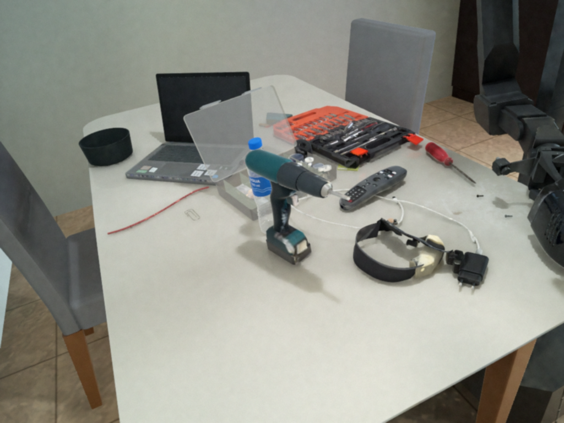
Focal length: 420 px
- Camera distance of the point at [557, 222]?
- 27.9 inches
- Could you estimate how far the socket tool case at [321, 124] is from the camera?
- 52.9 inches
- ok so the black strap at [392, 274] and the grey remote control at [367, 189], which one is further away from the camera in this shot
- the grey remote control
- farther from camera: the black plug charger at [471, 264] than the clear parts organizer box at [228, 150]?
- no
